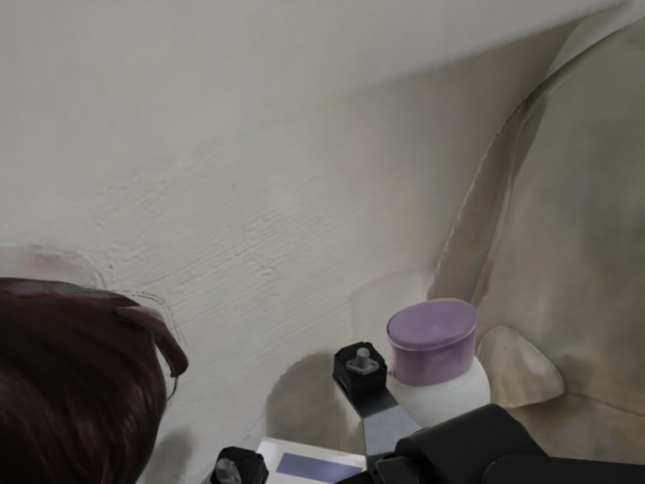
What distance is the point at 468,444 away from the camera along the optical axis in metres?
0.964

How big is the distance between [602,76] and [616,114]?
1.41 inches

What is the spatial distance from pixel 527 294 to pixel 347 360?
19.6cm

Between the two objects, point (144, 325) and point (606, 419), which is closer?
point (144, 325)

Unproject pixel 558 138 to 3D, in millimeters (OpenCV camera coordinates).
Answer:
(161, -71, 1211)

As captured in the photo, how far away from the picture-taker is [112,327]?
38.23 inches

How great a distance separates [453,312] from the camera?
3.839 feet

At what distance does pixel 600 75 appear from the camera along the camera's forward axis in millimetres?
1212

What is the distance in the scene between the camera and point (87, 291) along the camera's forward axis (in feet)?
3.243

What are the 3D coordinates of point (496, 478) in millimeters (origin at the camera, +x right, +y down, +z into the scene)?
(91, 124, 926)

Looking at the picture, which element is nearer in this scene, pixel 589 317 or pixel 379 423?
pixel 379 423

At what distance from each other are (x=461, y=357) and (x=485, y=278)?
0.376ft

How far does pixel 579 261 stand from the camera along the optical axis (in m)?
1.193

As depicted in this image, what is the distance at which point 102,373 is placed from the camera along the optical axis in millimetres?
947

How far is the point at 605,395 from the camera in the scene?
1181 millimetres

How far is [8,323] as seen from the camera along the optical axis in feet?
3.052

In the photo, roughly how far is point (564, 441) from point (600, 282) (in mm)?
115

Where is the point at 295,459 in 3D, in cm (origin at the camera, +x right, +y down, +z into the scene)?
(-1.8, 14.6, 119.3)

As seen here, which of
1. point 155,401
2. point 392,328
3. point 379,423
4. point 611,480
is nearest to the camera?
point 611,480

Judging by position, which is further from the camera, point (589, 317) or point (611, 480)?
point (589, 317)

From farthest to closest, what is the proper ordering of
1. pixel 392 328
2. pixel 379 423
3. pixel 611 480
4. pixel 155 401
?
1. pixel 392 328
2. pixel 379 423
3. pixel 155 401
4. pixel 611 480

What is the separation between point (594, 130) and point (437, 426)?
302mm

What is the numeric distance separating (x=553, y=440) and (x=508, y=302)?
0.331 ft
